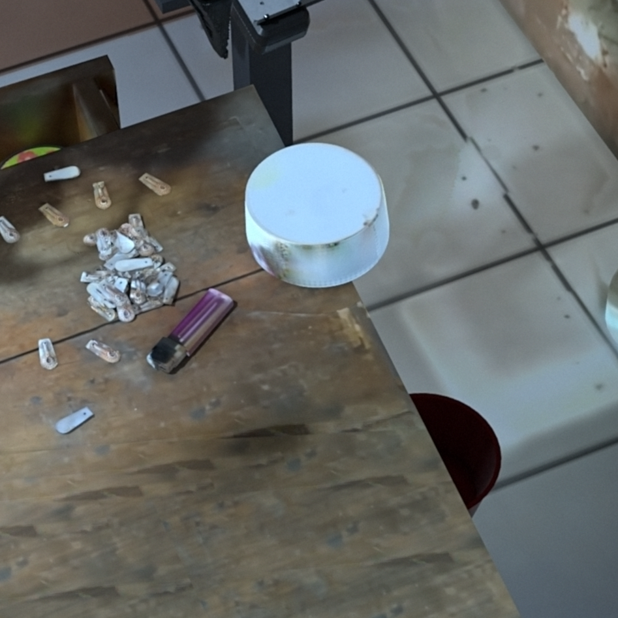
Measured across, the white round plastic container comes to 0.10 metres.
The z-distance from the camera to the white round plastic container is 1.40 metres.
